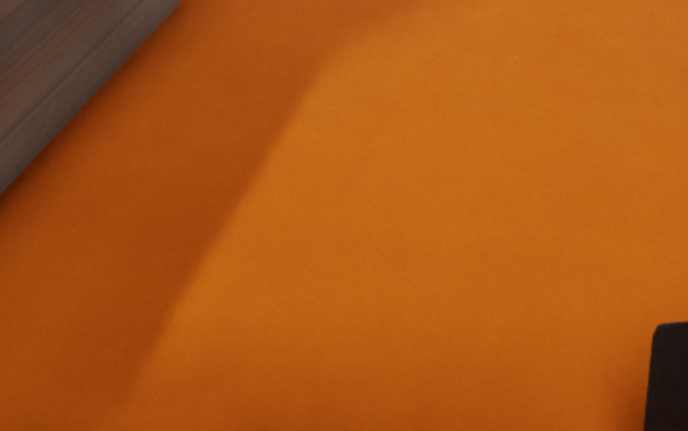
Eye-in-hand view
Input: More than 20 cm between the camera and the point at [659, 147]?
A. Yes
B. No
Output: B.
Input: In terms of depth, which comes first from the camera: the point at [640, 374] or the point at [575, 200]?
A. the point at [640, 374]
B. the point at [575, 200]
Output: A.
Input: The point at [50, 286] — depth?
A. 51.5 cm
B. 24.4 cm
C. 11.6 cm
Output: C.
